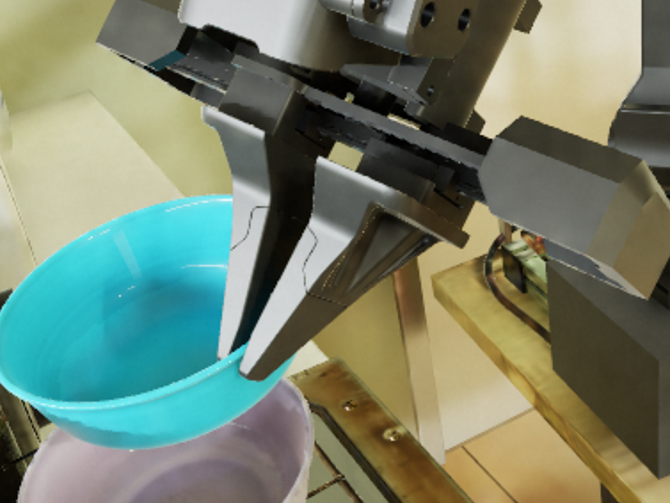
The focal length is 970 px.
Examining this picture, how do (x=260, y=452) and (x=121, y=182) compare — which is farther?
(x=121, y=182)

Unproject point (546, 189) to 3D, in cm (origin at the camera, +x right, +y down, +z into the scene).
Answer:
(5.1, -1.5, 23.6)

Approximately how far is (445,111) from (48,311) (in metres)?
0.177

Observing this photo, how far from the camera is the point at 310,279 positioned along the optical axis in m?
0.282

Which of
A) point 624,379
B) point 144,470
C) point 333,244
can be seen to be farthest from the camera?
point 624,379

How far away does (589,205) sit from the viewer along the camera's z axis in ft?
0.757

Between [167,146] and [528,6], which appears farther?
[167,146]

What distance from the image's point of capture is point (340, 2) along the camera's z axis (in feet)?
0.706

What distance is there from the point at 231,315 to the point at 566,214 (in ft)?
0.363

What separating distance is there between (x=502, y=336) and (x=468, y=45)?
0.692 meters

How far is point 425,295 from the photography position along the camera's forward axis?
5.612 feet

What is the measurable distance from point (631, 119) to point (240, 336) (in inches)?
15.63

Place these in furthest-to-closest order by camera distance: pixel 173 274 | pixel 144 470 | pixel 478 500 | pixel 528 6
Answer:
pixel 478 500 > pixel 144 470 > pixel 173 274 > pixel 528 6

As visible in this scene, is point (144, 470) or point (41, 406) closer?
point (41, 406)

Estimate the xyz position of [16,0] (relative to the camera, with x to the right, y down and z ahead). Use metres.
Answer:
(-0.394, -0.310, 1.169)

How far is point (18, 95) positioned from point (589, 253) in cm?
111.3

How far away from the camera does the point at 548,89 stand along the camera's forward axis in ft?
5.371

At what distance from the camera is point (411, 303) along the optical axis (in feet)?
5.454

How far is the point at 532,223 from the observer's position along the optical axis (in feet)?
0.774

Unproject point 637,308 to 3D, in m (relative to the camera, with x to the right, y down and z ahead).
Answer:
(0.214, 0.040, 0.699)

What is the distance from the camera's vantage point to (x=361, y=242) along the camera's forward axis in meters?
0.295

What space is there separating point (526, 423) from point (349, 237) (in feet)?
5.681

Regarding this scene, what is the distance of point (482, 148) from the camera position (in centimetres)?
27.3
